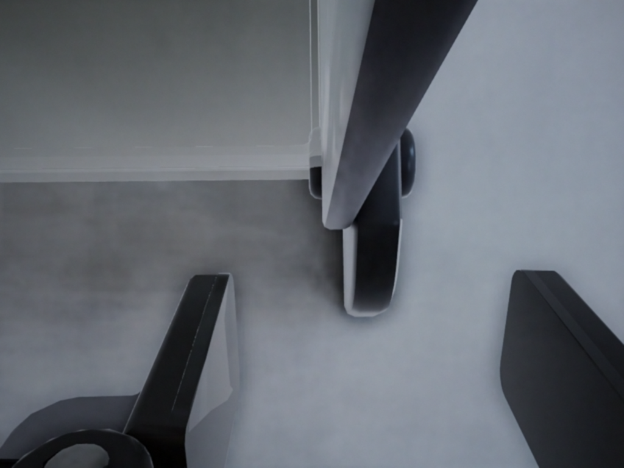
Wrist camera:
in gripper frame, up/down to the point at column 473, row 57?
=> Up: 37 mm.
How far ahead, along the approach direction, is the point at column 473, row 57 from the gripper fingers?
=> 46 mm.
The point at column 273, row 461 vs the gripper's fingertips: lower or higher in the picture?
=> Lower.
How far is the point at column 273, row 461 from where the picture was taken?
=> 114 mm.
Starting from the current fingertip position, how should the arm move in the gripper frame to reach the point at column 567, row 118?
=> Right: 44 mm, up: 26 mm, forward: 40 mm.
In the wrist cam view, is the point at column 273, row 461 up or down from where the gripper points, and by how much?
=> Down: 36 mm.
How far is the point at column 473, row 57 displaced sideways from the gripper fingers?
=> Right: 25 mm.
